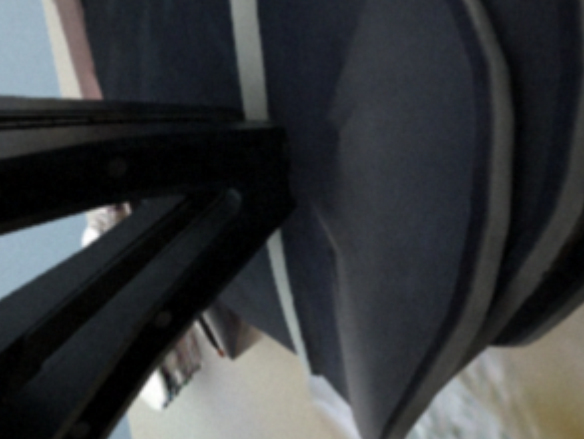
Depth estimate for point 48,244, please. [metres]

Point 48,244 has a depth from the camera of 1.715 meters.

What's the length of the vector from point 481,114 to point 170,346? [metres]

The 3D distance between point 481,114 and point 170,346 comes to 0.073 meters.

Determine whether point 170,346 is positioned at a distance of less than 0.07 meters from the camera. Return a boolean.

false

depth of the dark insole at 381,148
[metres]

Relative to the camera, the dark insole at 381,148 sits at a depth of 0.088 meters.

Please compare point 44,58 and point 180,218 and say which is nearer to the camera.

Comparing point 44,58 with point 180,218, the nearer to the camera is point 180,218.

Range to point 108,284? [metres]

Measured from the camera, point 108,284 is 0.128 meters away.

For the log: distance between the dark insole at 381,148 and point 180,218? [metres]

Measured in 3D, the distance from the dark insole at 381,148 to point 180,218 is 0.050 meters.

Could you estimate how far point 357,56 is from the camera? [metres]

Seen from the camera, point 357,56 lies at a depth of 0.098 meters.

